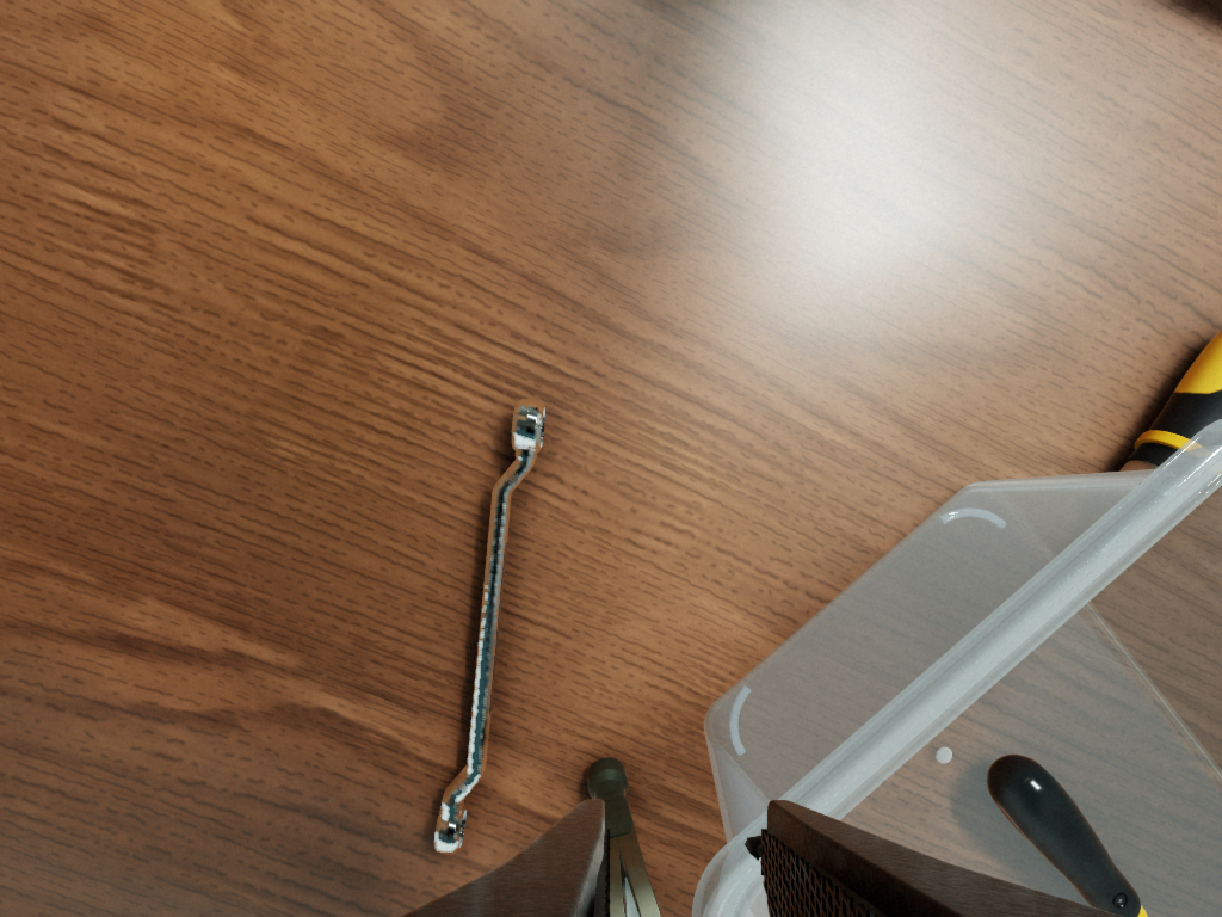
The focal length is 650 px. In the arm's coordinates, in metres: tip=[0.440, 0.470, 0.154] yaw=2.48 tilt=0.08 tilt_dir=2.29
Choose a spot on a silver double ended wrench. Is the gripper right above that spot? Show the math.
Silver double ended wrench: at (493, 582)
Going straight down, the gripper lands at: (603, 575)
Gap right in the picture ≈ -0.039 m
Gap up in the picture ≈ 0.001 m
Picture right, in the arm's axes = (cos(yaw), sin(yaw)) = (cos(2.48), sin(2.48)) = (-0.789, 0.614)
Picture up, in the arm's axes = (-sin(yaw), cos(yaw)) = (-0.614, -0.789)
Move = gap right × picture right + gap up × picture up = -0.039 × (-0.789, 0.614) + 0.001 × (-0.614, -0.789) = (0.030, -0.025) m
Target = tip + move = (0.440, 0.470) + (0.030, -0.025) = (0.470, 0.445) m
Length of the move = √(0.030² + (-0.025)²) = 0.039 m
Lined up (within 0.02 m)? 0.039 ≥ 0.02, so no
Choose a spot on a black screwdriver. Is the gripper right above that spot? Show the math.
Black screwdriver: at (1062, 849)
Going straight down, the gripper lands at: (603, 575)
Gap right in the picture ≈ 0.165 m
Gap up in the picture ≈ -0.097 m
Picture right, in the arm's axes = (cos(yaw), sin(yaw)) = (cos(2.48), sin(2.48)) = (-0.789, 0.614)
Picture up, in the arm's axes = (-sin(yaw), cos(yaw)) = (-0.614, -0.789)
Move = gap right × picture right + gap up × picture up = 0.165 × (-0.789, 0.614) + (-0.097) × (-0.614, -0.789) = (-0.071, 0.178) m
Target = tip + move = (0.440, 0.470) + (-0.071, 0.178) = (0.369, 0.648) m
Length of the move = √((-0.071)² + 0.178²) = 0.192 m
Lined up (within 0.02 m)? 0.192 ≥ 0.02, so no
